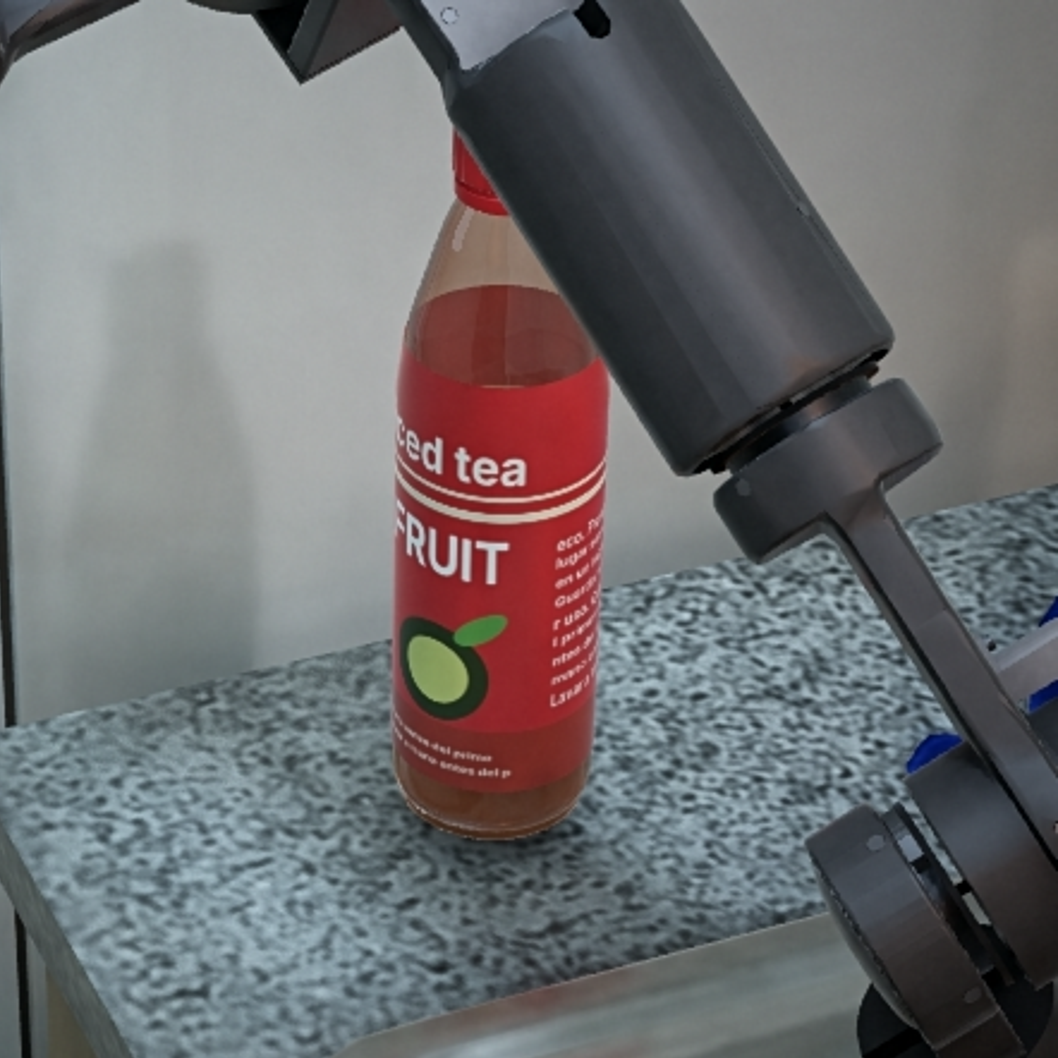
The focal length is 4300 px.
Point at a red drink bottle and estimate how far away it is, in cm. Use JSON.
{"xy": [463, 415], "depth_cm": 121.2}
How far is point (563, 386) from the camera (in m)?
1.210
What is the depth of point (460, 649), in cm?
125.6
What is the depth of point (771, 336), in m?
0.956
